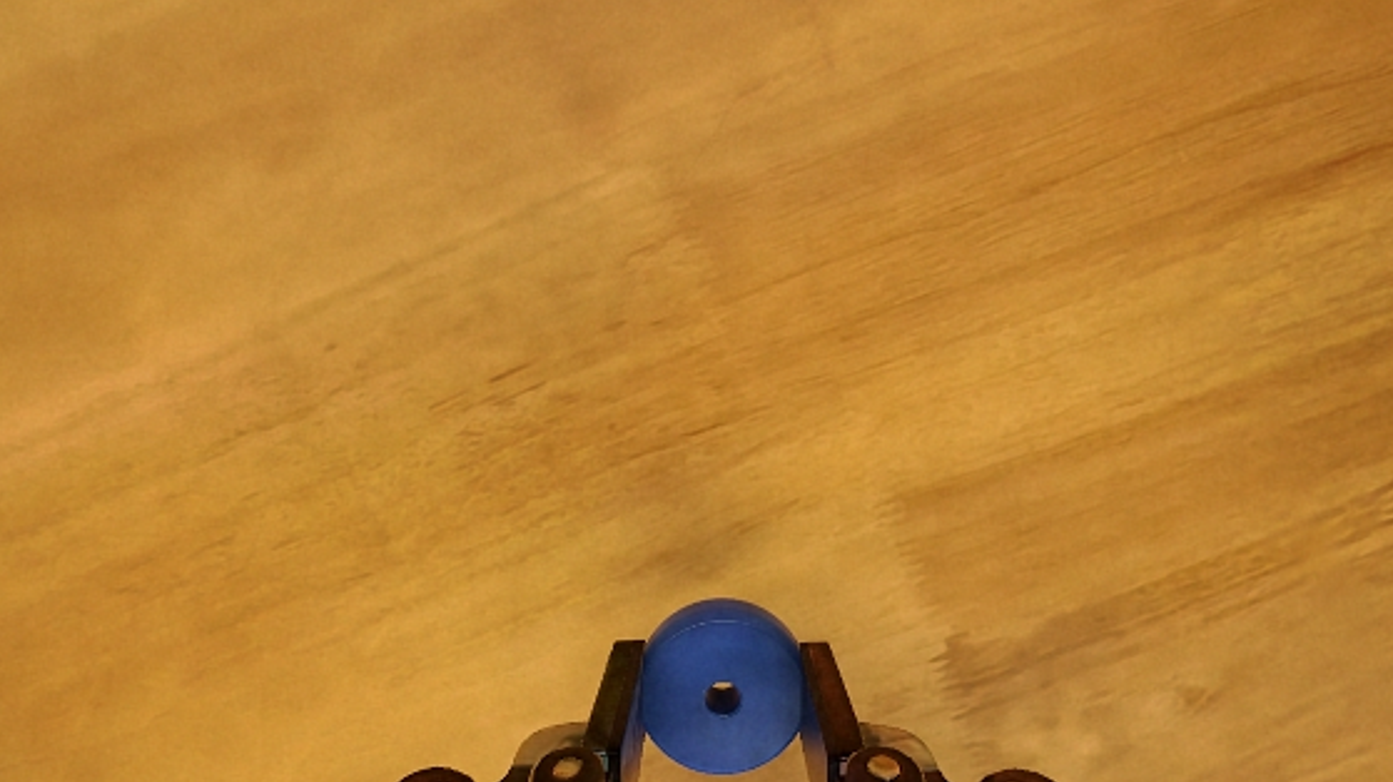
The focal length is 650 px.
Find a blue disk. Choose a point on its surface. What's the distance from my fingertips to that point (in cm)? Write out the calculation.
Where the fingertips would meet: pixel (722, 680), depth: about 14.9 cm
Blue disk: pixel (701, 720), depth: about 14.1 cm
Ahead = object depth - fingertip depth = 14.1 - 14.9 = -0.8 cm
Right of the fingertips: about -0.5 cm
Down from the fingertips: about 0.5 cm
Distance = sqrt(ahead^2 + right^2 + down^2) = sqrt((-0.8)^2 + (-0.5)^2 + 0.5^2) = 1.1 cm
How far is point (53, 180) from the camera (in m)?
0.169
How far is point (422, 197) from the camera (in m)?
0.170
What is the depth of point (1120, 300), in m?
0.173
